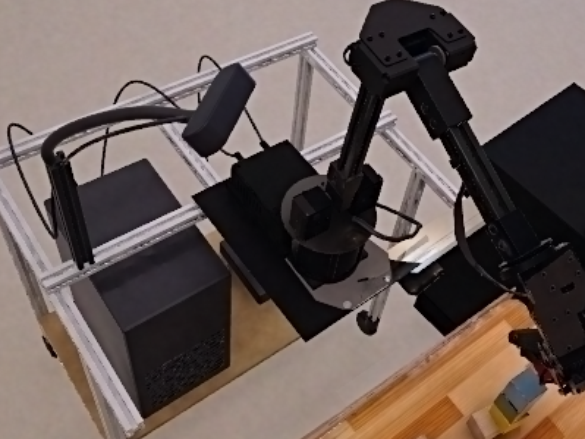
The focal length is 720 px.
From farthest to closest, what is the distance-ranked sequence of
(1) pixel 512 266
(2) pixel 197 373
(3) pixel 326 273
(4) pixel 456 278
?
(4) pixel 456 278
(2) pixel 197 373
(3) pixel 326 273
(1) pixel 512 266

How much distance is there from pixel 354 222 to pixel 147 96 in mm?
415

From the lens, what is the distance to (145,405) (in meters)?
1.165

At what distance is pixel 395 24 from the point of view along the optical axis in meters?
0.573

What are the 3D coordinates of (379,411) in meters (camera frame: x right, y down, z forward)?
(0.101, 0.222, 0.847)

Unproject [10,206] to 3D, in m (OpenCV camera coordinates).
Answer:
(-0.356, -0.019, 0.966)

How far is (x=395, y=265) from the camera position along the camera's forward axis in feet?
2.993

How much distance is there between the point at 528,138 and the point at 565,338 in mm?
684

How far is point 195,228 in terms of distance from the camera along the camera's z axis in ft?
3.477

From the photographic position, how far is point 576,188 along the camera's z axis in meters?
1.098

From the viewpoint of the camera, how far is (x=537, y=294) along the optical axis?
1.774 feet

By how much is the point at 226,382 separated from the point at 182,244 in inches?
12.49

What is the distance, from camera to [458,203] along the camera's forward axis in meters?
0.600

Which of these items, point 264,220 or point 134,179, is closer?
point 264,220

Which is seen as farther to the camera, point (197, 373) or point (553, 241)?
point (197, 373)

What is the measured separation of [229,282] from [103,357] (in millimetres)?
227

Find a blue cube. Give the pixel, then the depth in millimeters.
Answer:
(527, 395), 741 millimeters

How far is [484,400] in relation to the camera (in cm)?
86.2
